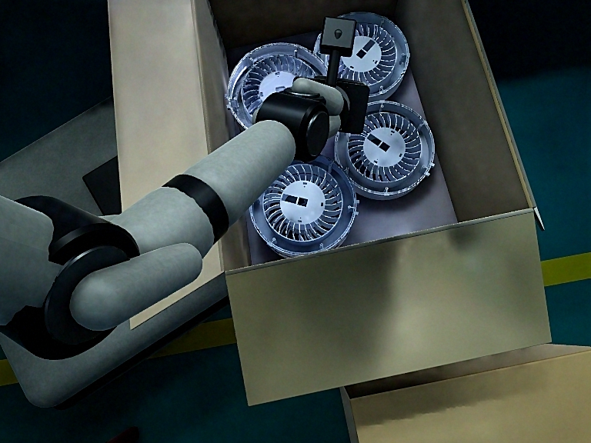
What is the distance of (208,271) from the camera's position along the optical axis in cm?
53.8

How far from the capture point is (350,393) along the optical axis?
677 mm

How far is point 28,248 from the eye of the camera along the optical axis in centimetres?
25.2

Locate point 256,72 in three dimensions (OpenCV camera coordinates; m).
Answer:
(-0.061, -0.233, 0.766)

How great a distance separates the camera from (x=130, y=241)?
313 mm

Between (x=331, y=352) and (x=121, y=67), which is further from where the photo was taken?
(x=121, y=67)

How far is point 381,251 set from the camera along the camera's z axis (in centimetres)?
54.0

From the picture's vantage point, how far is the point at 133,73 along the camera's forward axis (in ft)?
1.949

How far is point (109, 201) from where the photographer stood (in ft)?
3.030

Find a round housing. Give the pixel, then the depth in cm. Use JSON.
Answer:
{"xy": [395, 114], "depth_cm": 79.7}

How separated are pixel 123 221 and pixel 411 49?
648mm

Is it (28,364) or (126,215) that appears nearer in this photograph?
(126,215)

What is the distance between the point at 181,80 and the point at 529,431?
61.2cm

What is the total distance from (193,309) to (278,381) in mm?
393

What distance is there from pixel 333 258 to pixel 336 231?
0.209 metres

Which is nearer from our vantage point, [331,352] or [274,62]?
[331,352]

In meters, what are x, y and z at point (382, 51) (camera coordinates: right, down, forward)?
(0.147, -0.290, 0.835)

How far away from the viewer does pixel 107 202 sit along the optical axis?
92.3 cm
